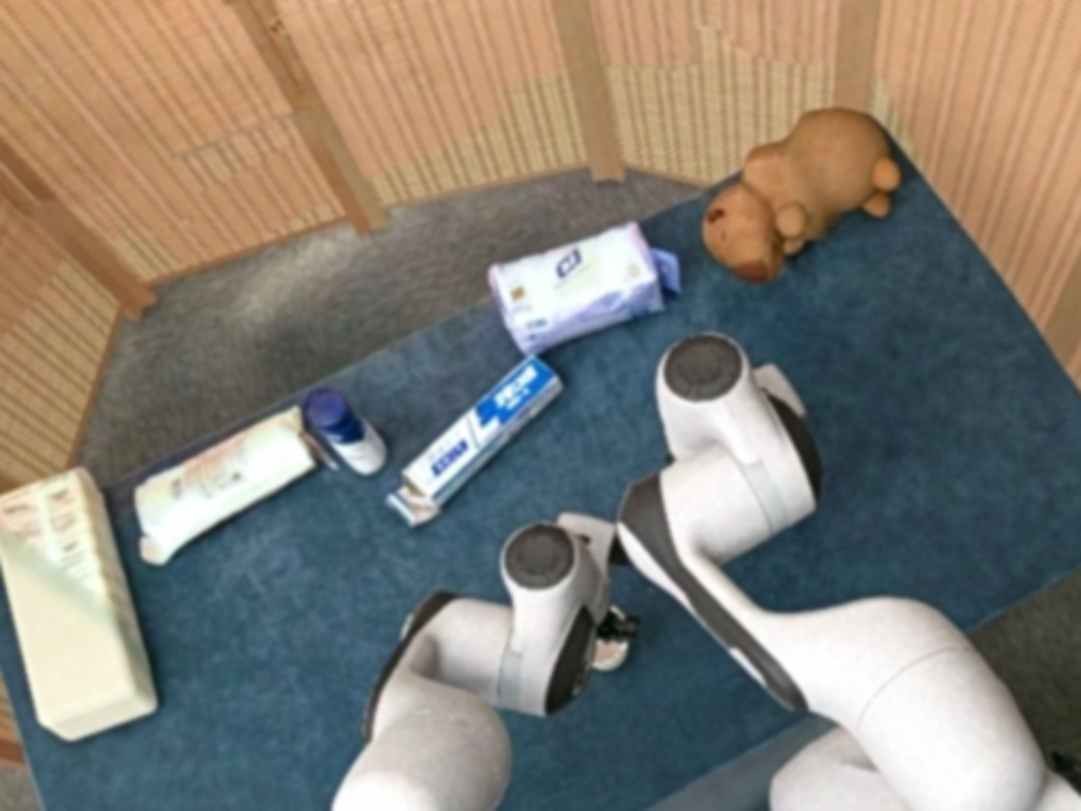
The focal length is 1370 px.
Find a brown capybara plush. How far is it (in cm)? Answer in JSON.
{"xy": [828, 159], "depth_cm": 181.4}
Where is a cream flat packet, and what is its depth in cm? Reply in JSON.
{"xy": [170, 526], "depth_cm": 179.0}
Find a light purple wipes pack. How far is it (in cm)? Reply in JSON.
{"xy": [550, 303], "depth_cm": 178.3}
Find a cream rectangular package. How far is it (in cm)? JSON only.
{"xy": [84, 616], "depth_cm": 169.7}
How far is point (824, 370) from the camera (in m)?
1.83
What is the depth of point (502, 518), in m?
1.78
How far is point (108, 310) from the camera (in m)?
2.71
